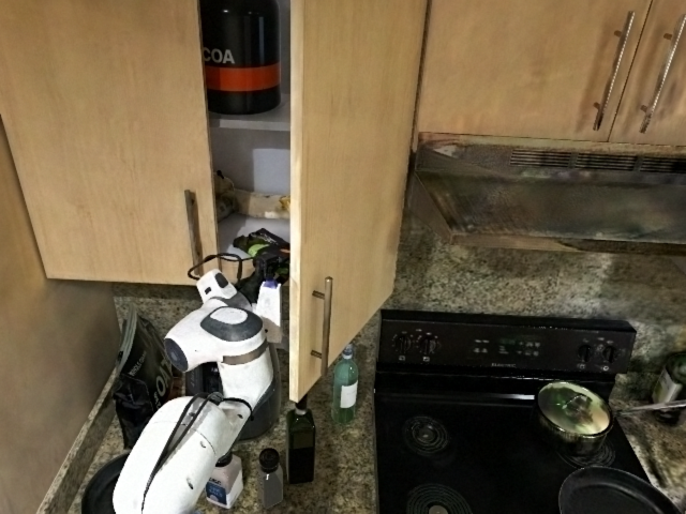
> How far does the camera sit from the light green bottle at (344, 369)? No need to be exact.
1.6 m
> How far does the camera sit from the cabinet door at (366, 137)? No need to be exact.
0.9 m
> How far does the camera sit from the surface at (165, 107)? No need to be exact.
1.0 m
